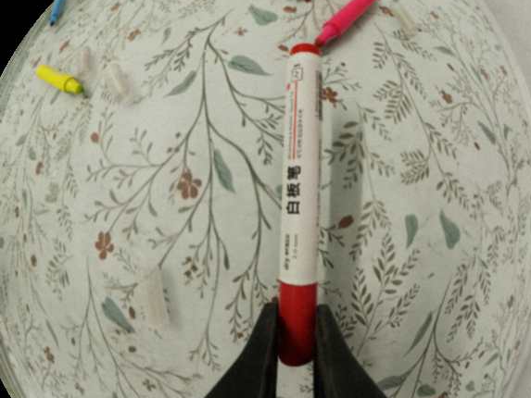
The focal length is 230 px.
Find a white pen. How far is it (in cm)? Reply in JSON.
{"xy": [303, 120], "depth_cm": 8.2}
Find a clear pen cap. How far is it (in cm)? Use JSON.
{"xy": [410, 25], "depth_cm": 12.9}
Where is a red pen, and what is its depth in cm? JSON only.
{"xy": [363, 2], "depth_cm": 12.2}
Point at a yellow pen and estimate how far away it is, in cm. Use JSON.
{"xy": [79, 88], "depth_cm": 9.7}
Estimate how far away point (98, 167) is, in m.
0.114
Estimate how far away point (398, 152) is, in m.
0.141
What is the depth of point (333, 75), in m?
0.134
